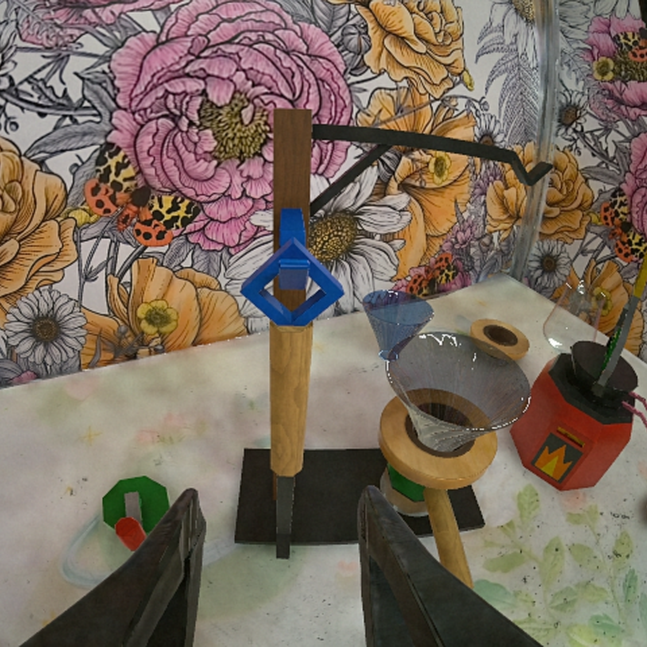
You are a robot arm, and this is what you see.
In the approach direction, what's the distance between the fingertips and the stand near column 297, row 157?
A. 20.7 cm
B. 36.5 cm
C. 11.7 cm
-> C.
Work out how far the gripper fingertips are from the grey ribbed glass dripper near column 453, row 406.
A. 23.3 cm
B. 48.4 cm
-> A.
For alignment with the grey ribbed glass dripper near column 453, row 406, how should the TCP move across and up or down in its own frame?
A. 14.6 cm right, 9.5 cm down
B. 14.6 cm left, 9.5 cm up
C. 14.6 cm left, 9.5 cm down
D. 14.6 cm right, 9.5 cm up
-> A.
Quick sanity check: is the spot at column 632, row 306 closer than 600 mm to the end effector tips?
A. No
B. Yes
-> B.
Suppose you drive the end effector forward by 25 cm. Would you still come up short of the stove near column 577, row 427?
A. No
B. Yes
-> A.
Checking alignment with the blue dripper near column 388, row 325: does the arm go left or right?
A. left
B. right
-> B.
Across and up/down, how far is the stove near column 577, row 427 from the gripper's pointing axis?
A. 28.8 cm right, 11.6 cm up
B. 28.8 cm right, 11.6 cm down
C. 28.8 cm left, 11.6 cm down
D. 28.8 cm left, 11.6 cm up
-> B.
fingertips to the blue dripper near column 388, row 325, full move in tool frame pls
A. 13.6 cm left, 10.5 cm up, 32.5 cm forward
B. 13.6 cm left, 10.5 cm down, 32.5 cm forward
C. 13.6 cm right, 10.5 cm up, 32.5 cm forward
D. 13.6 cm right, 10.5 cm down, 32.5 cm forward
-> D.
